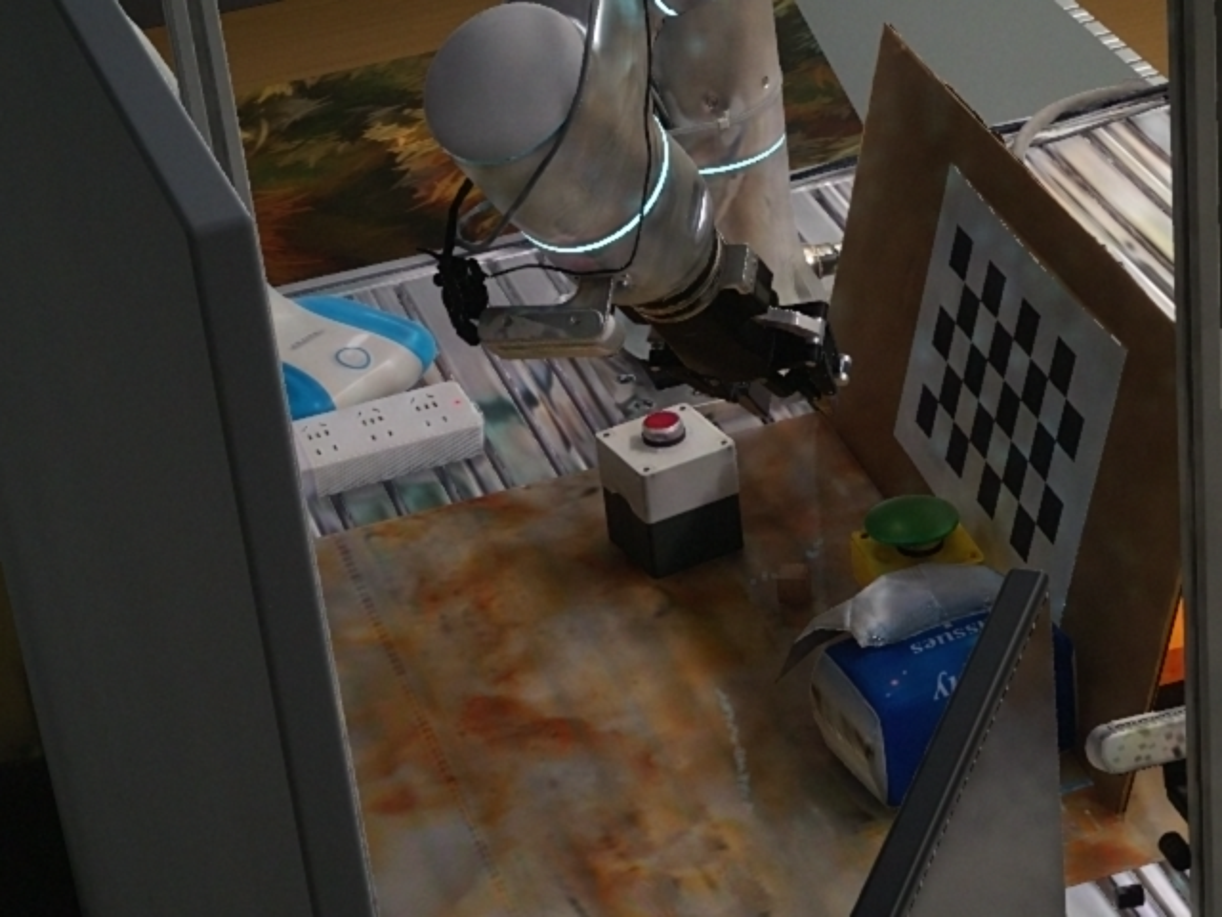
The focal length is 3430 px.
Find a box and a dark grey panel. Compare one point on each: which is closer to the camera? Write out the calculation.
Box: pixel (667, 486), depth ≈ 232.1 cm
Dark grey panel: pixel (990, 768), depth ≈ 140.8 cm
Compare the depths: 140.8 < 232.1
Closer to the camera: dark grey panel
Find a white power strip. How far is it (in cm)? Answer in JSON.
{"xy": [401, 434], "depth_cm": 250.8}
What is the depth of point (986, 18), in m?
3.642
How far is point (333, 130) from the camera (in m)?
3.564
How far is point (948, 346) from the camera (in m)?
2.310
